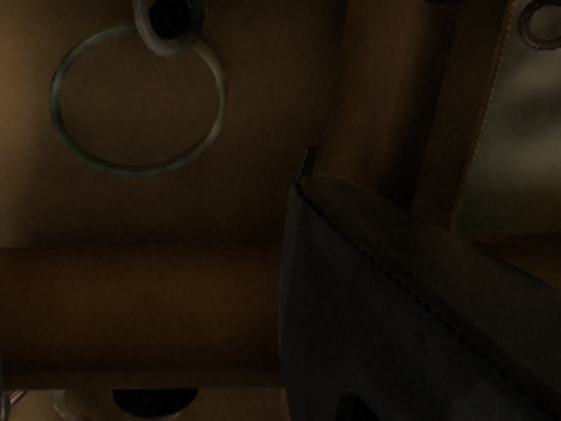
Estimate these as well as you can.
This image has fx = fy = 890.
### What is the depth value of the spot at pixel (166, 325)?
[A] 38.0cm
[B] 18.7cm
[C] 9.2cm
C

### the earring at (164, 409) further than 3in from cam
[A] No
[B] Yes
B

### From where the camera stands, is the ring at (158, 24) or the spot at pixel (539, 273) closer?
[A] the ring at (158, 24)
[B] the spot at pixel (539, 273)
A

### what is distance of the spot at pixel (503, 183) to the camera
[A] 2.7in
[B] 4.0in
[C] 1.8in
B

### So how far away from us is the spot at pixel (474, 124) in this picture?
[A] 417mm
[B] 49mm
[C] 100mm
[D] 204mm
C

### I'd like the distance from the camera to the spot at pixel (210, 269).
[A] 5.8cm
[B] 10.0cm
B

